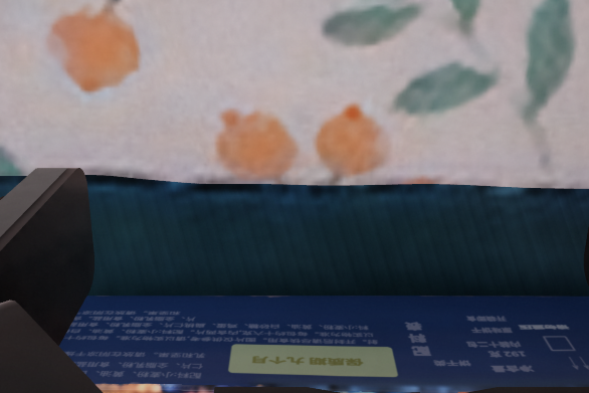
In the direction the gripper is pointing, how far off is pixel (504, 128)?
That'd be 7.7 cm.
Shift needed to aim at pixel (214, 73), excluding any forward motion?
2.9 cm to the left and 1.0 cm up.
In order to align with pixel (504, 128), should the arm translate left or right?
Confirmed: right.
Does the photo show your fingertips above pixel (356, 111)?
No.
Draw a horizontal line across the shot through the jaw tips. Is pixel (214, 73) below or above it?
Pixel (214, 73) appears above the jaw tips in the shot.
